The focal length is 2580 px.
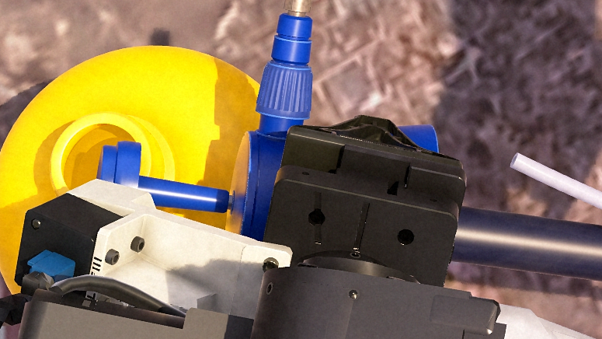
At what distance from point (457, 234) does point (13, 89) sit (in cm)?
33.8

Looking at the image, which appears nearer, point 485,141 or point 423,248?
point 423,248

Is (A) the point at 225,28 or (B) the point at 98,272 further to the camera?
(A) the point at 225,28

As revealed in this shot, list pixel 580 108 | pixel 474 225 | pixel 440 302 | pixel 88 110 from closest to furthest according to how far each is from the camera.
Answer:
1. pixel 440 302
2. pixel 474 225
3. pixel 88 110
4. pixel 580 108

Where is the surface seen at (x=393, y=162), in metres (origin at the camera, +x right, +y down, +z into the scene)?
(0.032, -0.003, 0.893)

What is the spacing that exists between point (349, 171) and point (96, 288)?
11.3 centimetres

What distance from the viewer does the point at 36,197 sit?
1041 millimetres

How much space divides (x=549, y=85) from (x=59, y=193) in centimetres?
30.0

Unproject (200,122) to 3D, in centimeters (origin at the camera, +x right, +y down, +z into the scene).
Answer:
(-4.1, -1.9, 103.7)

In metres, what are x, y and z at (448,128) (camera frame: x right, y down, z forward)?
(0.069, -0.019, 1.215)

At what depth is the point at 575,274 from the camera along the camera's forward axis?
985 millimetres

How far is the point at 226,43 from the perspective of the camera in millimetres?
1233

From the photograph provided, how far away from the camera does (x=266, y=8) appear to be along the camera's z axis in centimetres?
123.3

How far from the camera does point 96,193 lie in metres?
0.918

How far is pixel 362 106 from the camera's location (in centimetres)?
122.4

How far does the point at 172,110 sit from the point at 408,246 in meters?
0.187

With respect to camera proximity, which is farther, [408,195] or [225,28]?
[225,28]

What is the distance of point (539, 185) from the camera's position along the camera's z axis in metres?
1.194

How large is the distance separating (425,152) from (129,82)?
181mm

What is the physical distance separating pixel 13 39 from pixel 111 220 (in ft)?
1.155

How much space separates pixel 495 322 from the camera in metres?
0.721

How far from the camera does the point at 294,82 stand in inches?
37.68

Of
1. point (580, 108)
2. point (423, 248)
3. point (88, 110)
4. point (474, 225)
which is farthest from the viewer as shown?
point (580, 108)
